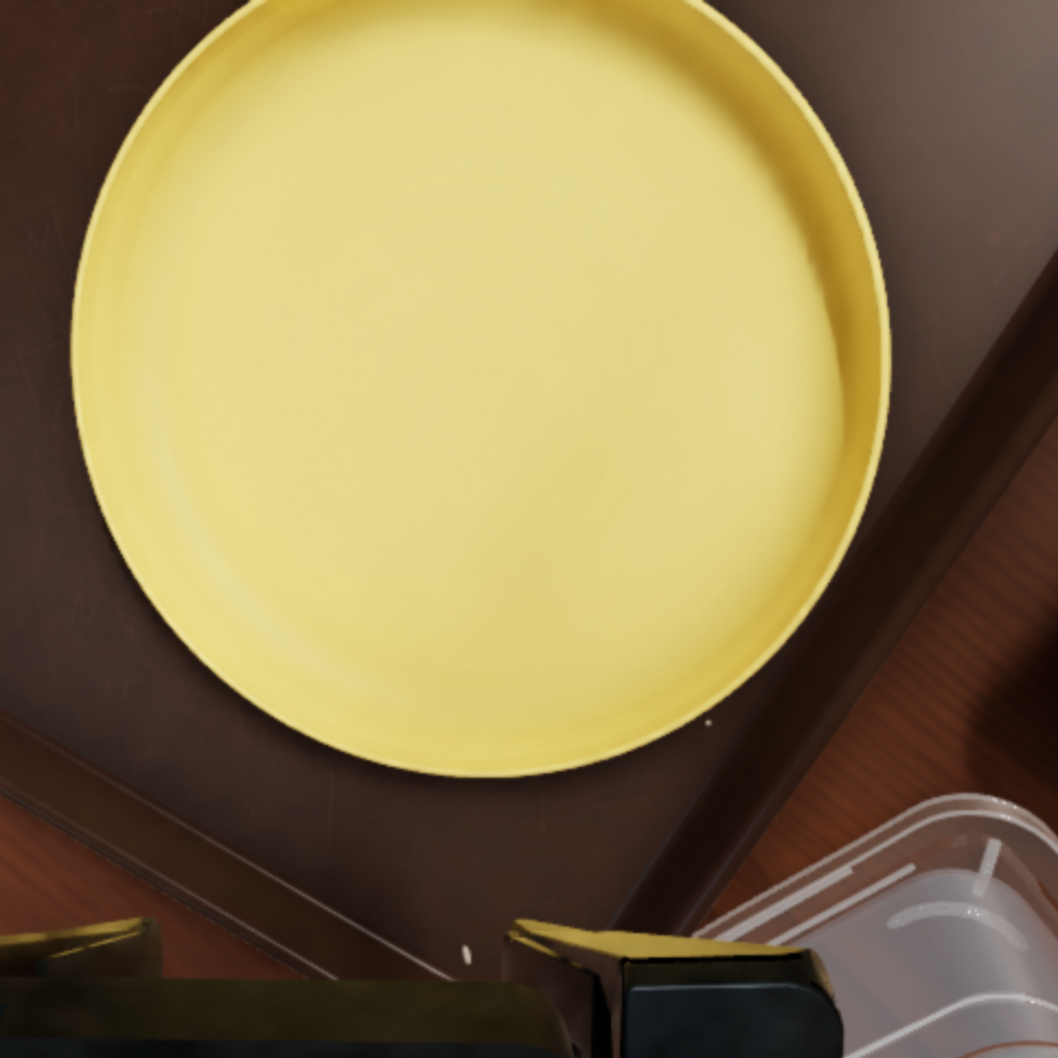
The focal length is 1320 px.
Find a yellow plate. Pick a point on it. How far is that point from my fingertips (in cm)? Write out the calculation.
Where the fingertips would meet: at (322, 965), depth ~ 19.8 cm
Yellow plate: at (415, 511), depth ~ 32.6 cm
Ahead = object depth - fingertip depth = 32.6 - 19.8 = 12.8 cm
Right of the fingertips ~ 1.7 cm
Down from the fingertips ~ -7.9 cm
Distance = sqrt(ahead**2 + right**2 + down**2) = sqrt(12.8**2 + 1.7**2 + (-7.9)**2) = 15.1 cm
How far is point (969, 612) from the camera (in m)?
0.304
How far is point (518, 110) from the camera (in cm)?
29.2
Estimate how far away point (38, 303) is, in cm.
34.0
